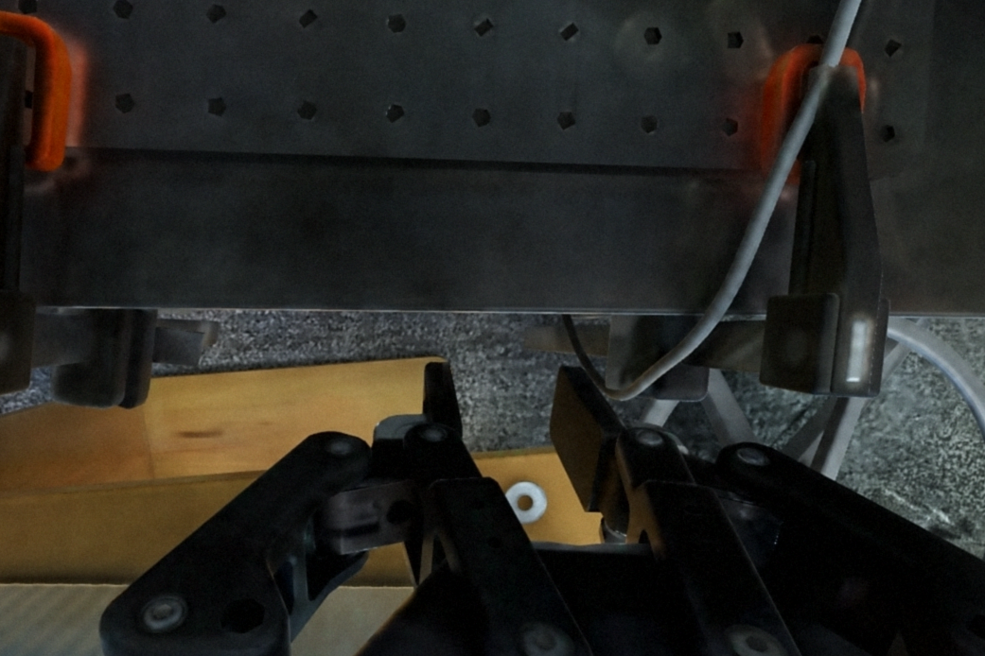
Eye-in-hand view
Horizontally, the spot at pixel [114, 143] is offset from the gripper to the left.
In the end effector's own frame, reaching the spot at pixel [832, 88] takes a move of 94 millimeters to the right, 76 millimeters up and 37 millimeters forward.
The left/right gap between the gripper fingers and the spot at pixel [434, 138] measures 16 millimeters to the left.
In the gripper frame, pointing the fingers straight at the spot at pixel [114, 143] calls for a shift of 107 millimeters to the left and 62 millimeters up.
